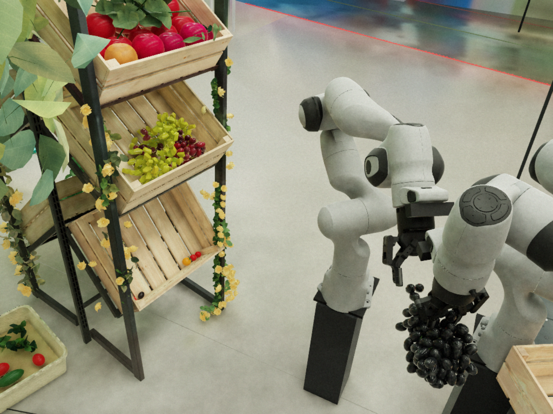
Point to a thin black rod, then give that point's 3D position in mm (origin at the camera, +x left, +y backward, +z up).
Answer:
[528, 151], at (-1353, -2527, 300)

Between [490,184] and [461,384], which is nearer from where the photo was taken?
[490,184]

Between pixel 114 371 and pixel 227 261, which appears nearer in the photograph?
pixel 114 371

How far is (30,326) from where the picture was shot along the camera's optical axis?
76.70 inches

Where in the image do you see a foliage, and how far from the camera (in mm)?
(123, 19), 1230 mm

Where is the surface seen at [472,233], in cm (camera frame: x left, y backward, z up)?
(-27.6, -66.4, -3.7)

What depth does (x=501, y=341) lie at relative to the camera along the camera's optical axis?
132.9 cm

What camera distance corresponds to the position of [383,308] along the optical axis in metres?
2.203

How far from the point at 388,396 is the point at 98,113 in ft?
4.778

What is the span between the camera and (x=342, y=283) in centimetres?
147.8

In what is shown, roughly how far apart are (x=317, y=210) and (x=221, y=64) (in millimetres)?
1482

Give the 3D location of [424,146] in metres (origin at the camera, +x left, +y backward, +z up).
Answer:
(-0.299, -0.950, 0.122)

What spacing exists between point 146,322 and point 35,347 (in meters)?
0.433

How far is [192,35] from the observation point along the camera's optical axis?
1.300 metres

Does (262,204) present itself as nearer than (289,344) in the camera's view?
No

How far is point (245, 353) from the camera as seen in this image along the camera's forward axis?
1942 millimetres

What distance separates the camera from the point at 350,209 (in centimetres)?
133.3

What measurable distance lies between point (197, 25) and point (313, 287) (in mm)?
1387

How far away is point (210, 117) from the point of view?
1611 millimetres
